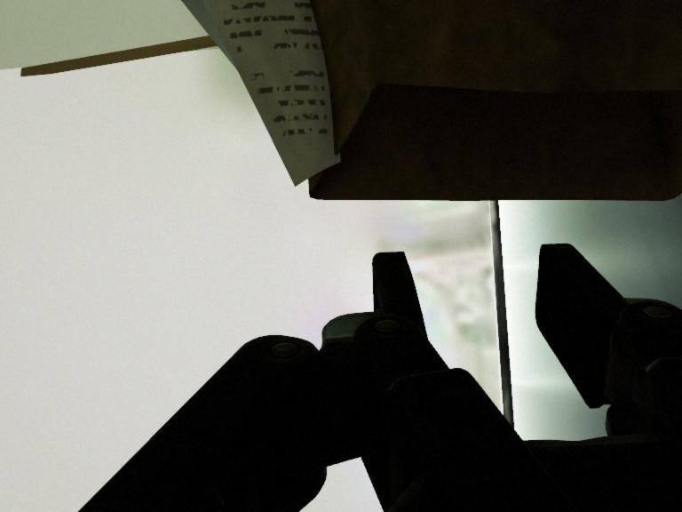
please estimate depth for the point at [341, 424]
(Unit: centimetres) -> It's roughly 12.1 cm from the lens.
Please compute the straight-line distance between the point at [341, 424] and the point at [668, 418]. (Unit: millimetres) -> Somewhere around 51 mm.
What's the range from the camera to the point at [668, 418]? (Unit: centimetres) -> 9.6 cm, roughly.
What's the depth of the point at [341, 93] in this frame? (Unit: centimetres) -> Its depth is about 25.1 cm.
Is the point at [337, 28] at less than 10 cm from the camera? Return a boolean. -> false
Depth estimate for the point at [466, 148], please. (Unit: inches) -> Its depth is about 11.3 in.
